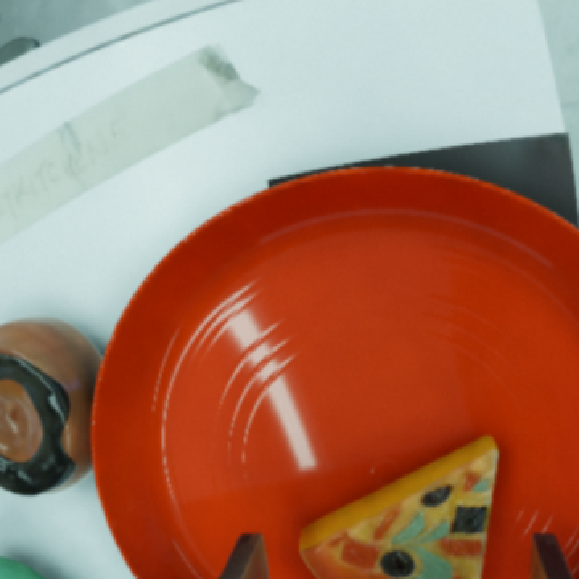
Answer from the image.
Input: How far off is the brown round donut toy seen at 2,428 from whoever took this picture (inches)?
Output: Approx. 7.2 inches
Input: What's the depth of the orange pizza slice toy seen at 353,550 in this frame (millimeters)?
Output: Approx. 168 millimeters
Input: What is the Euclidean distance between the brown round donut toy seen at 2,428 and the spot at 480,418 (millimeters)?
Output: Approx. 154 millimeters
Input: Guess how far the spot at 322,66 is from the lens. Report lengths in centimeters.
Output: Approx. 16.8 centimeters
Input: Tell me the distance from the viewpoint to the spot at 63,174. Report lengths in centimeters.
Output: Approx. 18.8 centimeters
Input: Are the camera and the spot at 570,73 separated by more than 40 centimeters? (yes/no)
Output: Yes
